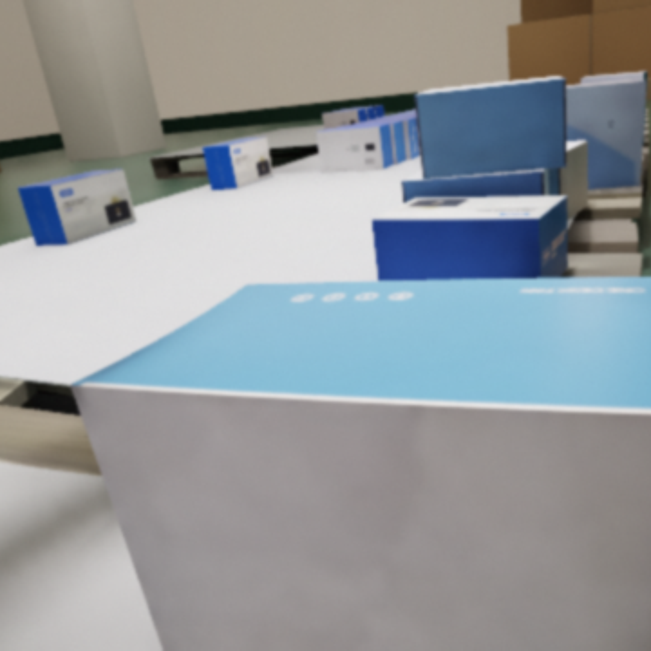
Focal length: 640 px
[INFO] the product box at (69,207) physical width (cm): 10.4
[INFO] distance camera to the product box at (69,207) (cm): 103.3
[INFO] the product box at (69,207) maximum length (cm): 17.4
